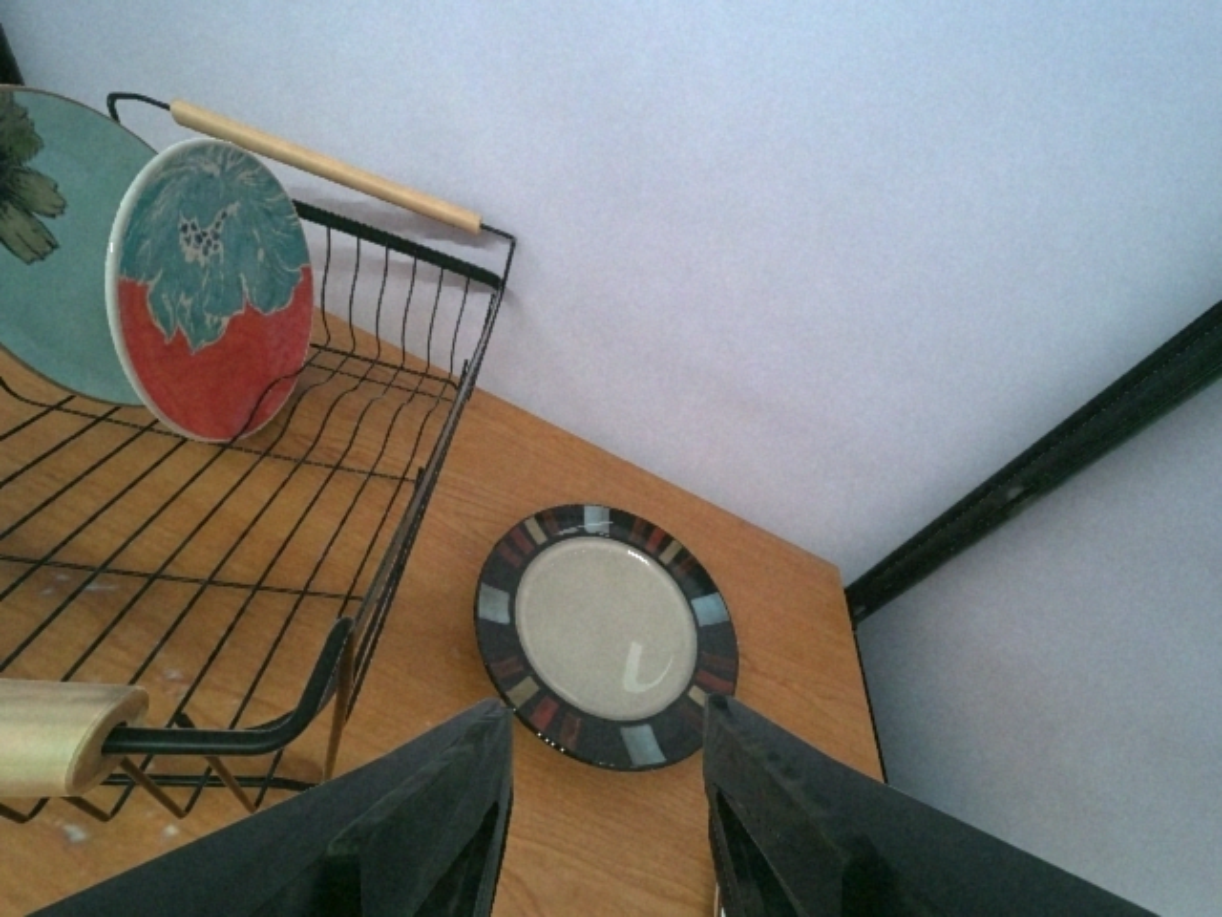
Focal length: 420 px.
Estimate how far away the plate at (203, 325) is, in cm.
28.2
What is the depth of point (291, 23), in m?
0.390
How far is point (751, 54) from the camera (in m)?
0.314
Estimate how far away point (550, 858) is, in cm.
23.8
